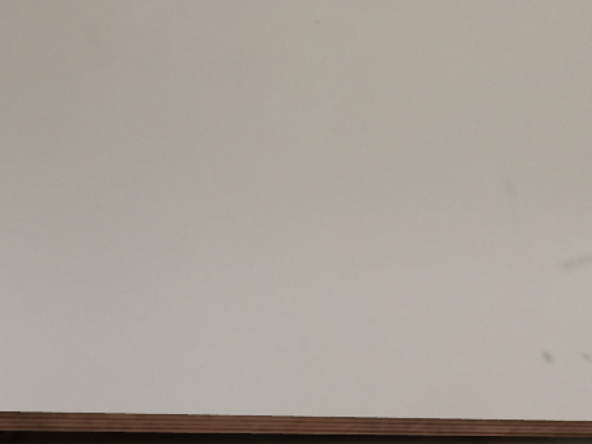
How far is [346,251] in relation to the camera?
1.791 ft

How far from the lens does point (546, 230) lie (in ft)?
1.921

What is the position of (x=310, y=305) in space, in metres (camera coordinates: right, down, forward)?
(0.007, 0.039, 0.525)

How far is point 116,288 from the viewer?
50.4 cm

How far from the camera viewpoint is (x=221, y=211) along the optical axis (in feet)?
1.768

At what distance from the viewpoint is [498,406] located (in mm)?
522

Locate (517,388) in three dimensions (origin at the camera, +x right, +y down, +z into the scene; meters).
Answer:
(0.105, 0.079, 0.530)

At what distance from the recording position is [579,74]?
0.655 m

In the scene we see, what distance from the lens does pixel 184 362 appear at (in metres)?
0.493

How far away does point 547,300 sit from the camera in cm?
56.2

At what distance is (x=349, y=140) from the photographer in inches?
22.92

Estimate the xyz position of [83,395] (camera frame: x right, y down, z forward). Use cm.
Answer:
(-8.7, 7.2, 47.4)
